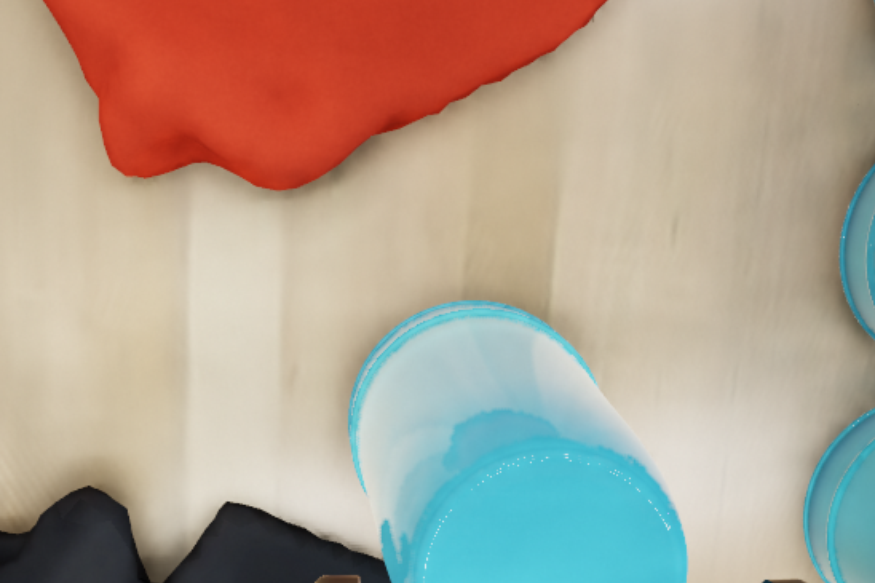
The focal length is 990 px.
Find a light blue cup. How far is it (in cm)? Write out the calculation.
Pixel: (494, 404)
Endpoints: (385, 563), (636, 437)
Apparent span = sqrt((636 - 385)^2 + (563 - 437)^2) = 281 px
Physical span ≈ 5.4 cm
Distance = focal length * physical span / apparent span = 990 * 5.4 / 281 = 19.0 cm
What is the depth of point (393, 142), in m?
0.276
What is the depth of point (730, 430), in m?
0.299
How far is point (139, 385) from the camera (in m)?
0.287
